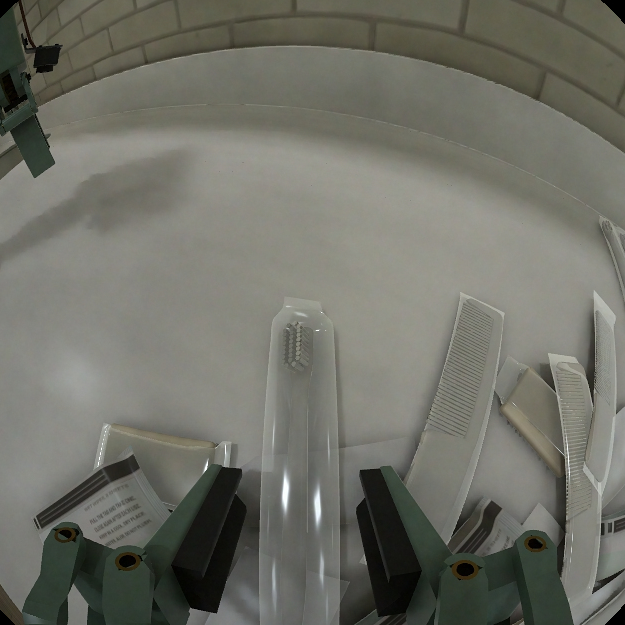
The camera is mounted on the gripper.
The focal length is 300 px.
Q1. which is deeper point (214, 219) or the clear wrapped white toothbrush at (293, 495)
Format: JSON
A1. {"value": "point (214, 219)"}

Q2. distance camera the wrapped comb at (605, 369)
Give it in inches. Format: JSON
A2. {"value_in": 5}

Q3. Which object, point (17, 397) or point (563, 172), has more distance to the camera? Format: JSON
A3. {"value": "point (563, 172)"}

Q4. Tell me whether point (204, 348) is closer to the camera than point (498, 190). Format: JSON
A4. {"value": true}

